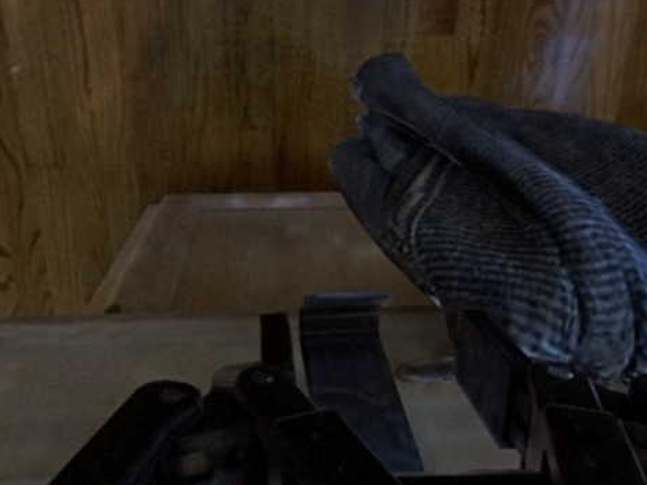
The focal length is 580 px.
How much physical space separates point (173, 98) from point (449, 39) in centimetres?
44.8

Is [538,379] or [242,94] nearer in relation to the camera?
[538,379]

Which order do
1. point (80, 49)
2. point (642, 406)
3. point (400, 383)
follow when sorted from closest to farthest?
point (642, 406) → point (400, 383) → point (80, 49)

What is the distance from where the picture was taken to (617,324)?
0.588 ft

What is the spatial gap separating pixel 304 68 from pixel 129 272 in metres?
0.53

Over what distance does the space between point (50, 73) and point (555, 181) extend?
2.866ft

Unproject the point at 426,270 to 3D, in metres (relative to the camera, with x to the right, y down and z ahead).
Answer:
(0.037, 0.010, 0.214)

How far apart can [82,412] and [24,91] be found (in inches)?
34.15

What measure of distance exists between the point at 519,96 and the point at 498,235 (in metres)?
0.85

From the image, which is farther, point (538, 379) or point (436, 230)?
point (436, 230)

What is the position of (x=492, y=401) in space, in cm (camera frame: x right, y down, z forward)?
(4.1, 3.9, 14.2)

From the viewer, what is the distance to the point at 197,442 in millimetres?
109

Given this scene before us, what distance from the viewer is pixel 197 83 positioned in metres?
0.92

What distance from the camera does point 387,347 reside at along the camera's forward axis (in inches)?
8.69

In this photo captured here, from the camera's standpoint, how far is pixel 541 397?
11.4 cm

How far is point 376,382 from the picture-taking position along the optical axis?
0.536ft

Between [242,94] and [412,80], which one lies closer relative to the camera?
[412,80]

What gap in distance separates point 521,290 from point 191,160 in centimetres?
83.4

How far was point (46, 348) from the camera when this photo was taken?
0.695 ft

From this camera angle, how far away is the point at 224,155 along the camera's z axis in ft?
3.16

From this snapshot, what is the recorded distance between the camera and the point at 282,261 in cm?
59.5

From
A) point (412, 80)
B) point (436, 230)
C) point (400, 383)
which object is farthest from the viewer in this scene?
point (412, 80)

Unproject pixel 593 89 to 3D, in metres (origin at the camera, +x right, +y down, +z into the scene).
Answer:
(0.443, -0.251, 1.004)
